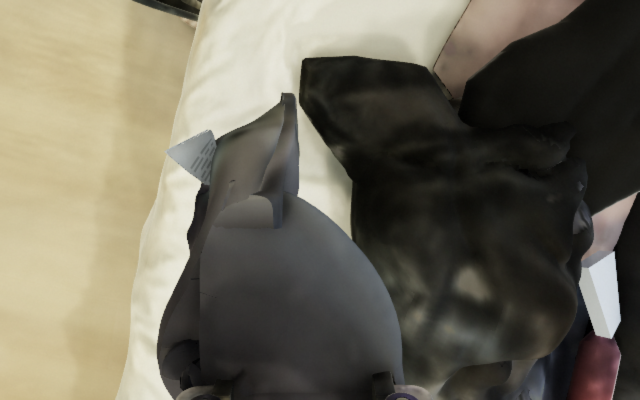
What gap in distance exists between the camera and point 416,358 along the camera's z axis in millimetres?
318

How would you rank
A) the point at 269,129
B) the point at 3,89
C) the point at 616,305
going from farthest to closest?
the point at 3,89 > the point at 616,305 > the point at 269,129

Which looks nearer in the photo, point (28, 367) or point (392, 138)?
point (392, 138)

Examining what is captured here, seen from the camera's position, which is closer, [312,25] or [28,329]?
[312,25]

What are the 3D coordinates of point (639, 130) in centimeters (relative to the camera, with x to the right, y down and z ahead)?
(22.1, -4.8, 30.6)

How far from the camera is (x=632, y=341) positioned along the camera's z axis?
404mm

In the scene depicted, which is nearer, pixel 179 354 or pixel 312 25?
pixel 179 354

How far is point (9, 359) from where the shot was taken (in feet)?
4.145

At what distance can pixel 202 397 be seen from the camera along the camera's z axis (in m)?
0.140

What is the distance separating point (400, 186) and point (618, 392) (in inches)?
12.53

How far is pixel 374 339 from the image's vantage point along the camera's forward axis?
0.158 metres

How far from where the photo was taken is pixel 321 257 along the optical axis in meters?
0.159

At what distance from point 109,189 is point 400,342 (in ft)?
3.592

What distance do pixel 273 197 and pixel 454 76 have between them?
0.283 m

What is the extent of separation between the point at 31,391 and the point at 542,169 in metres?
1.524

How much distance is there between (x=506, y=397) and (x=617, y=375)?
0.444 ft

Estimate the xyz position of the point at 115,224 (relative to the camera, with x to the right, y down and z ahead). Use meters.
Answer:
(-0.525, 0.063, 1.136)

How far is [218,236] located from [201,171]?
68 millimetres

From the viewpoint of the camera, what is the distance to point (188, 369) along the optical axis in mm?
161

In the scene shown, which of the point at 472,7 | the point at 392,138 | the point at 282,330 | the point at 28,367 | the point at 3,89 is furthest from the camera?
the point at 28,367

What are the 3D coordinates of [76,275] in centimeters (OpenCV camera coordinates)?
(-65.0, 20.1, 118.1)

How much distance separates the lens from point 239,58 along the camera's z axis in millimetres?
383

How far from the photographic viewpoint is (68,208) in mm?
1122
